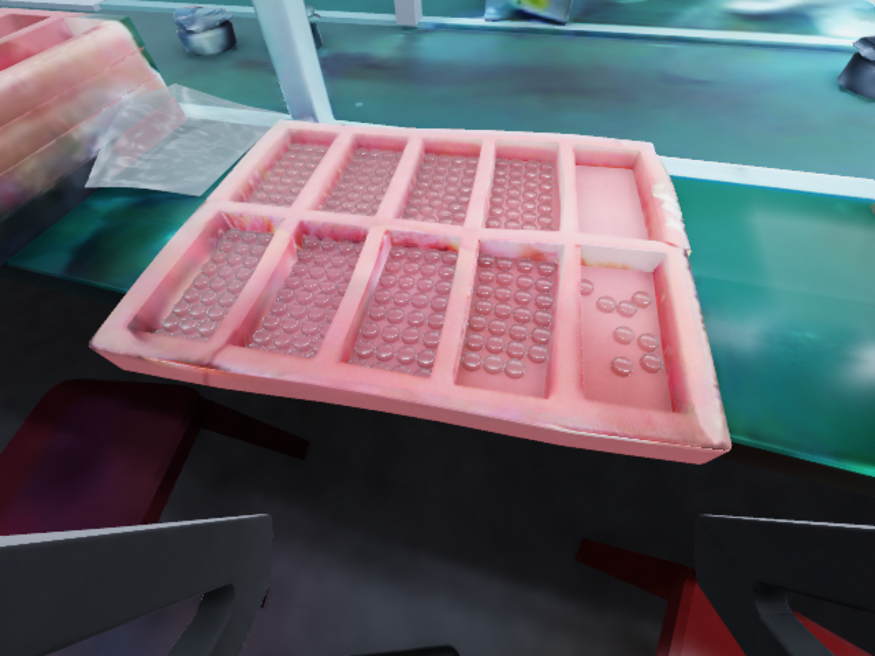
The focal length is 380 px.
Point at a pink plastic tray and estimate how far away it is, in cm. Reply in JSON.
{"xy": [361, 290], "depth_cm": 28.6}
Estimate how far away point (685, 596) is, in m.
0.460
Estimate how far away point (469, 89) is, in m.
0.538
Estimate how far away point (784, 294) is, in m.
0.300
